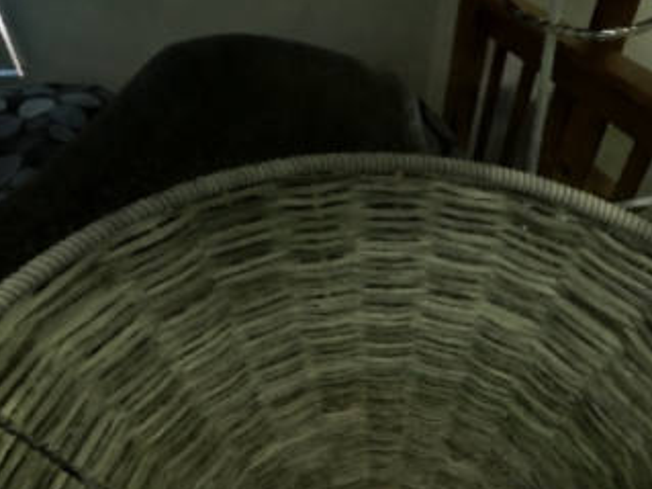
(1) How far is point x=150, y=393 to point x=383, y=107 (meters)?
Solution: Roughly 0.534 meters in a straight line.
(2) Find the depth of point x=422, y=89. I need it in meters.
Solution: It's about 1.273 meters away.
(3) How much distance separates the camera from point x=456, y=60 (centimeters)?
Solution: Somewhere near 114.9 centimeters.
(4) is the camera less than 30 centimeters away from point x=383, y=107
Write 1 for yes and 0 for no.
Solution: 0
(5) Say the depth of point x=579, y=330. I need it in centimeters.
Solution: Depth: 22.4 centimeters.
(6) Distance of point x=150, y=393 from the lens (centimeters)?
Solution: About 23.4 centimeters.
